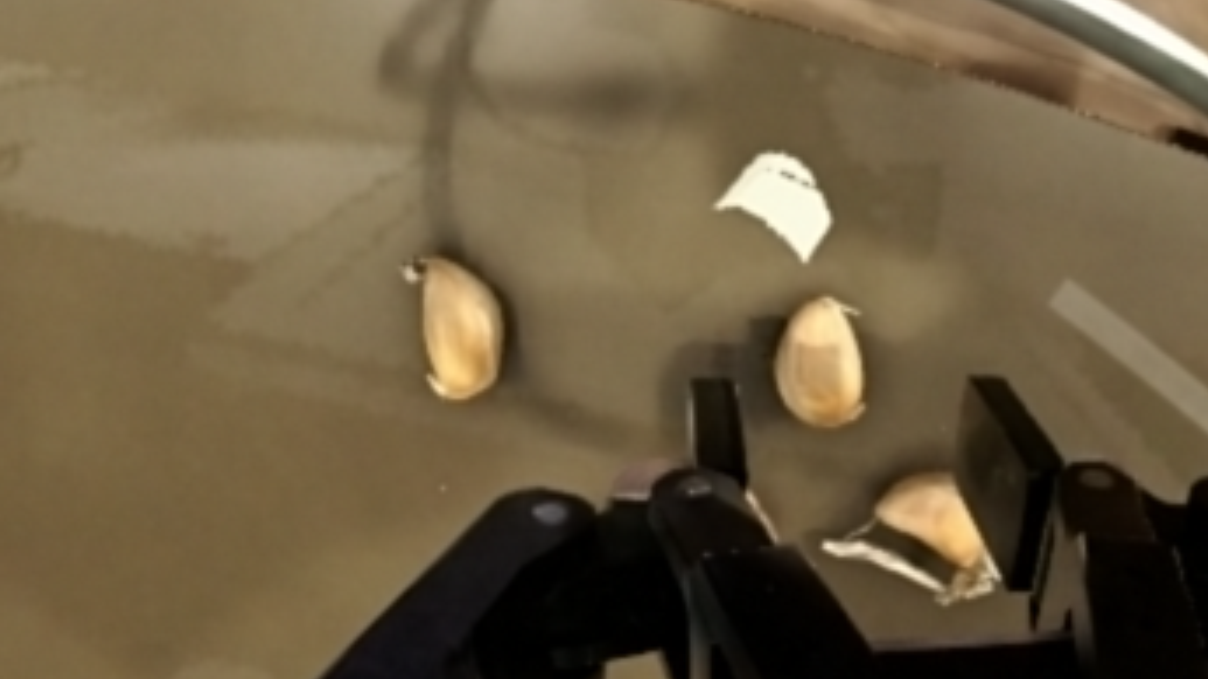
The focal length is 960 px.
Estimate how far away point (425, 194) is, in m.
0.207
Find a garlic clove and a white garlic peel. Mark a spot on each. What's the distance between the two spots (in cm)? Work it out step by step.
Garlic clove: at (821, 365), depth ≈ 20.8 cm
White garlic peel: at (810, 222), depth ≈ 20.8 cm
Gap in the image plane ≈ 3.2 cm
Depth gap = 20.8 - 20.8 = 0.0 cm
Total distance = √(gap in the image plane² + depth gap²) = √(3.2² + 0.0²) = 3.2 cm
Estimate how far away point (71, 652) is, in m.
0.257
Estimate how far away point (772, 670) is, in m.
0.082
